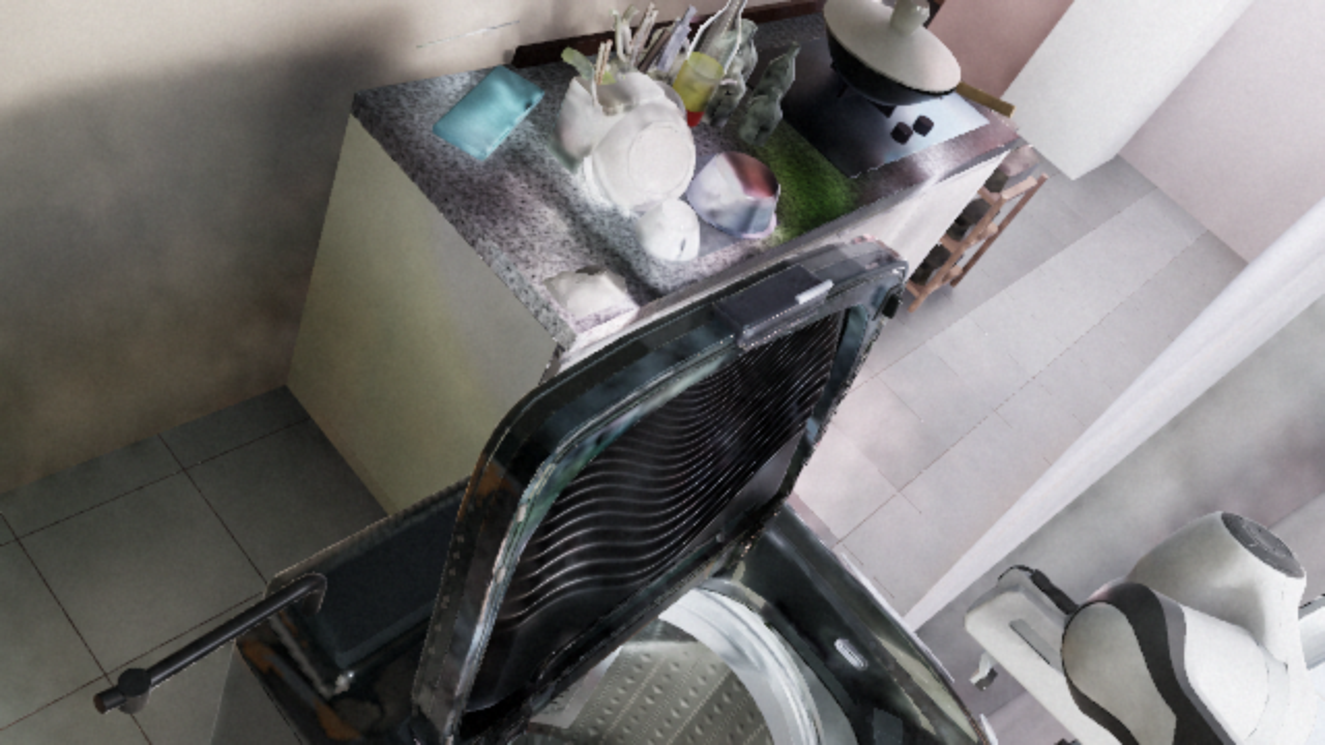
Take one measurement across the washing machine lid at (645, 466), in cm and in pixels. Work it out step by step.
Actual span ≈ 54.2 cm
Edges: (424, 645), (904, 258)
Span in pixels = √((904 - 424)² + (645 - 258)²) = 617 px
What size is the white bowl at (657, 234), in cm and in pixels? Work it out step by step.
Actual span ≈ 11.3 cm
Edges: (650, 210), (697, 257)
Span in pixels = √((697 - 650)² + (257 - 210)²) = 66 px
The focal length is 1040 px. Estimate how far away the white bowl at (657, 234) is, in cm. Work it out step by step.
Depth = focal length × actual span / span in pixels = 1040 × 11.3 / 66 = 178.1 cm
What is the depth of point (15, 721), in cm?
161.8
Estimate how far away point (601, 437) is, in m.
0.71
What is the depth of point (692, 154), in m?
1.77
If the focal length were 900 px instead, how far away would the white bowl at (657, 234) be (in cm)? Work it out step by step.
Depth = focal length × actual span / span in pixels = 900 × 11.3 / 66 = 154.1 cm
